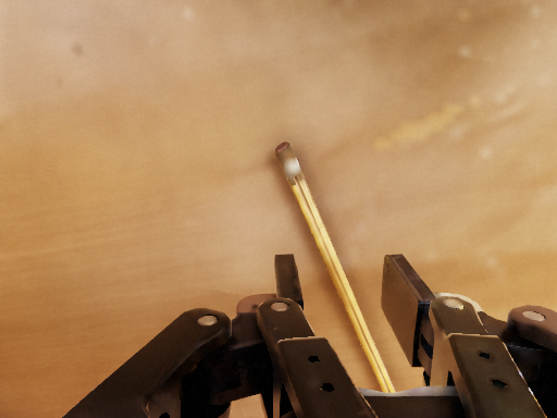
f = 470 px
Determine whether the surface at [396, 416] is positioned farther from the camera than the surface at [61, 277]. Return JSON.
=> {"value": false}
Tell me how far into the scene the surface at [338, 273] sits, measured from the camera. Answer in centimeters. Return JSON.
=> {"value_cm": 20.8}
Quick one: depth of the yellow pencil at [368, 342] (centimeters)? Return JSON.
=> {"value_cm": 22.9}
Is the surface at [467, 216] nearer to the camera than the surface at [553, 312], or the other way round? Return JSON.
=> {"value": "surface at [553, 312]"}
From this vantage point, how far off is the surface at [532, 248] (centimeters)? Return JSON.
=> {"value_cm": 20.1}
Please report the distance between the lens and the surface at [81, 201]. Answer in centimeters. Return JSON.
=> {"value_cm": 20.6}
